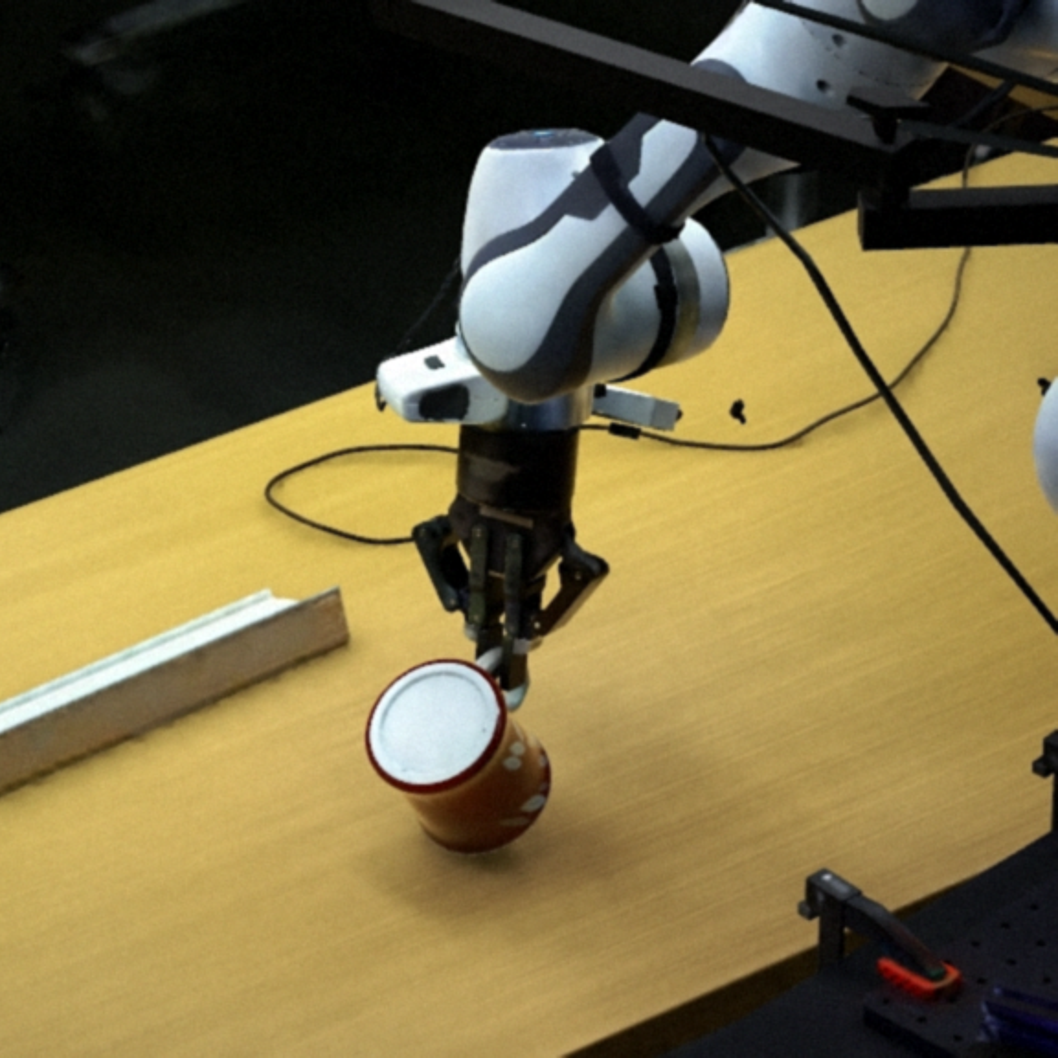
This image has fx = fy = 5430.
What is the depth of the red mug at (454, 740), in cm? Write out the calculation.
Real size: about 12.8 cm
Edge pixels: (436, 659), (480, 853)
Size in pixels = sqrt((480 - 436)^2 + (853 - 659)^2) = 199 px
Depth = focal length * real size / size in pixels = 5430 * 12.8 / 199 = 349.3 cm
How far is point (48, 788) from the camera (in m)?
3.494
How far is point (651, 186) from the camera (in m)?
3.114
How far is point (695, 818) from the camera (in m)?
3.445
